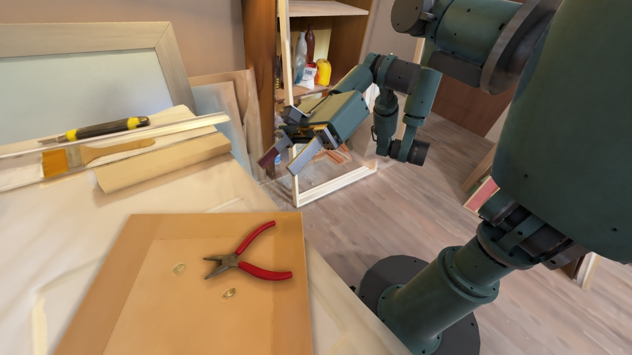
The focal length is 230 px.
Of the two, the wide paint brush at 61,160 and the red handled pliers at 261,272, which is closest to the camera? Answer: The red handled pliers.
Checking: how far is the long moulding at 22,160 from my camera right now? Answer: 0.416 m.
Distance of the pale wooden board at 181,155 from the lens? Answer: 0.462 m.
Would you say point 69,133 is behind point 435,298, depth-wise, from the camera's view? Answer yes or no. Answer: No.
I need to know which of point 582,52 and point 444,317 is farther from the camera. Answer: Point 444,317.
